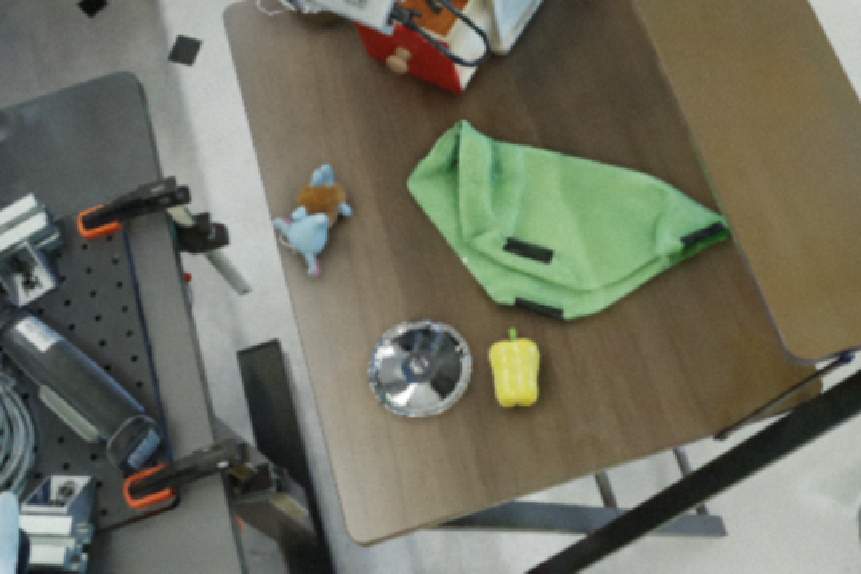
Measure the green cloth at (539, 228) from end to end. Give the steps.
Actual span: about 27.0 cm
Edges: (410, 191), (670, 267)
Span in pixels = sqrt((670 - 410)^2 + (267 - 191)^2) = 271 px
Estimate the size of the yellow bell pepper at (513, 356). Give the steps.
Actual span: about 7.1 cm
Edges: (513, 329), (513, 405)
Span in pixels = 405 - 329 = 76 px
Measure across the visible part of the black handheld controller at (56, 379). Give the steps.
Actual span: about 5.0 cm
Edges: (41, 398), (79, 351)
Span in pixels = sqrt((79 - 41)^2 + (398 - 351)^2) = 60 px
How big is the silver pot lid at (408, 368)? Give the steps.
Actual span: about 9.7 cm
Edges: (368, 368), (470, 368)
Span in pixels = 470 - 368 = 102 px
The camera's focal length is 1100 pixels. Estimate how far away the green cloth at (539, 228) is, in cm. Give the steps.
Depth = focal length * actual span / span in pixels = 1100 * 27.0 / 271 = 109.6 cm
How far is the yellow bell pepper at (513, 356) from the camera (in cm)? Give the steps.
Depth = focal length * actual span / span in pixels = 1100 * 7.1 / 76 = 102.8 cm
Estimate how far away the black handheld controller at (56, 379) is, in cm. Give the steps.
Depth = focal length * actual span / span in pixels = 1100 * 5.0 / 60 = 91.7 cm
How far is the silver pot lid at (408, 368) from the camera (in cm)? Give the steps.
Depth = focal length * actual span / span in pixels = 1100 * 9.7 / 102 = 104.6 cm
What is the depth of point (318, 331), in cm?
106.8
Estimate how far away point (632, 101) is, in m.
1.133
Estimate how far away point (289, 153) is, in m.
1.151
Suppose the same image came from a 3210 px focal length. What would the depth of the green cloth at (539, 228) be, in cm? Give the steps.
Depth = focal length * actual span / span in pixels = 3210 * 27.0 / 271 = 319.8 cm
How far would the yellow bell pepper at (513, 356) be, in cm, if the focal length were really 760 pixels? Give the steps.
Depth = focal length * actual span / span in pixels = 760 * 7.1 / 76 = 71.0 cm
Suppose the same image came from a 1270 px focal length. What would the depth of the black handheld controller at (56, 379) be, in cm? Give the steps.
Depth = focal length * actual span / span in pixels = 1270 * 5.0 / 60 = 105.8 cm
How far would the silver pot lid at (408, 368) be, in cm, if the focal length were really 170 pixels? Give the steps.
Depth = focal length * actual span / span in pixels = 170 * 9.7 / 102 = 16.2 cm
